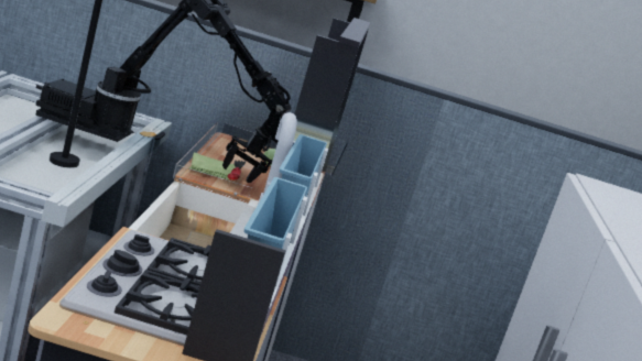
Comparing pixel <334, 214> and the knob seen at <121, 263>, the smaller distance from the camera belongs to the knob seen at <121, 263>.
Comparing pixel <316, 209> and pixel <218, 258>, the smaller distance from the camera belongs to pixel <218, 258>.
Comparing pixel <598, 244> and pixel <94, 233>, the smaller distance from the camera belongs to pixel <598, 244>.
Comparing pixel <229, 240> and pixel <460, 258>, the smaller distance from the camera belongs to pixel <229, 240>.
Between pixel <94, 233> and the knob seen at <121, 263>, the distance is 3 feet.
